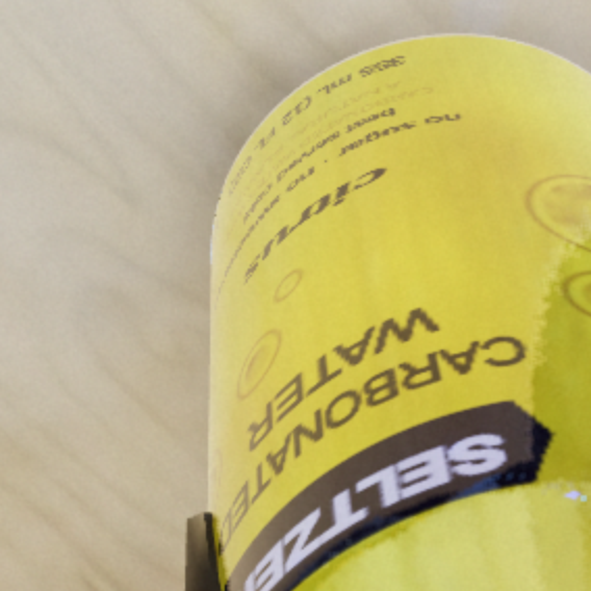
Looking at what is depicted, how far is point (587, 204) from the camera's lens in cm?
16.3

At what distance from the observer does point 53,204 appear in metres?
0.243

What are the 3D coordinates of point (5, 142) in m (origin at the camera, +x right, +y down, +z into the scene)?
(-0.046, -0.024, 0.237)

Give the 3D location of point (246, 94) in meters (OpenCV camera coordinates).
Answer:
(-0.008, -0.031, 0.234)

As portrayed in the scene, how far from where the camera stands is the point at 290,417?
144 millimetres

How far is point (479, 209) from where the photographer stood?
16.0 cm

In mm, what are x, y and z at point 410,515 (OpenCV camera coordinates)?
(9, 18, 121)

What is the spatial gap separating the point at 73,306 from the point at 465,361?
0.128 metres

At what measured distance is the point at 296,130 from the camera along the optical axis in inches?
7.73

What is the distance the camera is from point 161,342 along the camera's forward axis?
25.6cm

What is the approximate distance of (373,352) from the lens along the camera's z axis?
143 mm

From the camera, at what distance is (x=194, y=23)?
228mm

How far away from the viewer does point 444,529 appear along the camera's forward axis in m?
0.119
